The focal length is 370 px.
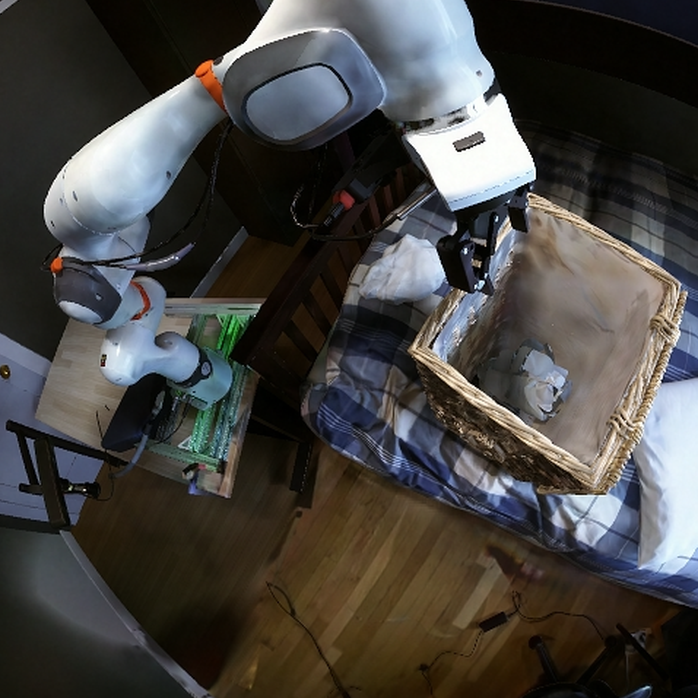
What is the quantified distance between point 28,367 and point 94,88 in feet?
4.464

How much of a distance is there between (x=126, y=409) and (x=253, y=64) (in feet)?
3.676

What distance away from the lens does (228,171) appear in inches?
68.60

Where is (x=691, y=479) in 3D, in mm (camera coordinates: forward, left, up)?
(594, -835, -321)

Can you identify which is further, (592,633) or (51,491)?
(592,633)

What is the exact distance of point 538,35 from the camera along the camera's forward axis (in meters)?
0.375

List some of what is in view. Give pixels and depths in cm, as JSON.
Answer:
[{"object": "small white cloth", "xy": [390, 278], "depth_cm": 104.2}, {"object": "crumpled cloth", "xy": [507, 374], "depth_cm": 79.9}]

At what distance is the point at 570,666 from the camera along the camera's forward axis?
0.969m

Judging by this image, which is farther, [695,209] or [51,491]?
[695,209]

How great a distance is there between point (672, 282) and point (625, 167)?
104.1 centimetres

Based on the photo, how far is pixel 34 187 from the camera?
1.093m

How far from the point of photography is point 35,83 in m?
0.861

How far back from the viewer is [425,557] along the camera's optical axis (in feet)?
4.474

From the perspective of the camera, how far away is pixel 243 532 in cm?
158.8

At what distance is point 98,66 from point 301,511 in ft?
7.452

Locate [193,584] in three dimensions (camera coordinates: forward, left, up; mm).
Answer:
(1517, 783, -1207)

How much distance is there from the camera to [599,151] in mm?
1144

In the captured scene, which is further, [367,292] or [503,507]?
[367,292]
